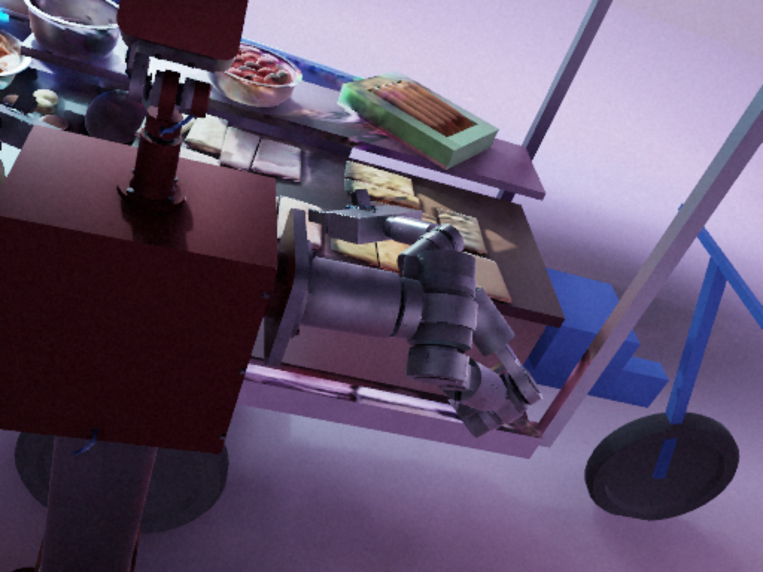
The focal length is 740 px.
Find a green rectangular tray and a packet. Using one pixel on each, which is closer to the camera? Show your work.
Green rectangular tray: pixel (468, 137), depth ≈ 207.2 cm
Packet: pixel (207, 136), depth ≈ 177.8 cm
Compare the depths: 177.8 < 207.2
Closer to the camera: packet
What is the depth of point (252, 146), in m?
1.827
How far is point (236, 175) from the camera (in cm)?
84.3
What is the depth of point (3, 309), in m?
0.721
